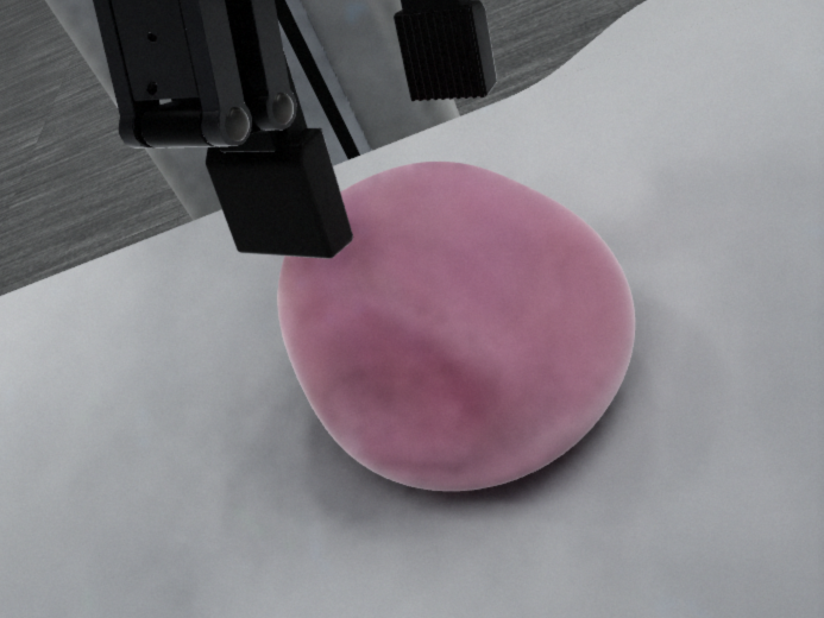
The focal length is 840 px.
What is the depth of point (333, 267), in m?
0.159
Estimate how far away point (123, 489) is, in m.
0.196
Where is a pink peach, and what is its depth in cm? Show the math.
Location: (452, 390)
Edges: (343, 450), (559, 203)
Size in the image = sqrt((559 - 343)**2 + (450 - 203)**2) = 328 px
Actual size ~ 6.4 cm
Depth = focal length * actual size / size in the image = 840 * 6.4 / 328 = 16.4 cm
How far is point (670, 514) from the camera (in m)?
0.144
